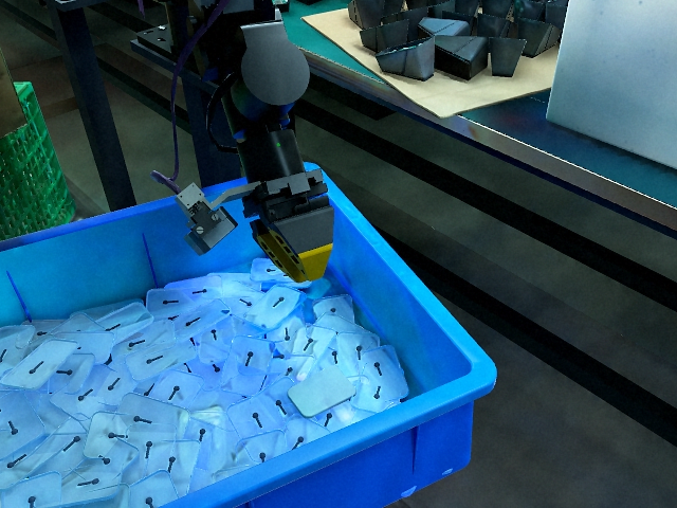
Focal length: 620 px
Q1. Let me know whether the cardboard sheet at pixel (x=451, y=102) is farther from the camera than 340mm.
A: Yes B: No
A1. A

Q2. Under 300mm from the camera, the translucent rounded plate at pixel (x=31, y=365)?
A: No B: Yes
A2. A

Q3. what is distance of the small white cover at pixel (x=315, y=397) to the camera
A: 1441mm B: 664mm
A3. B

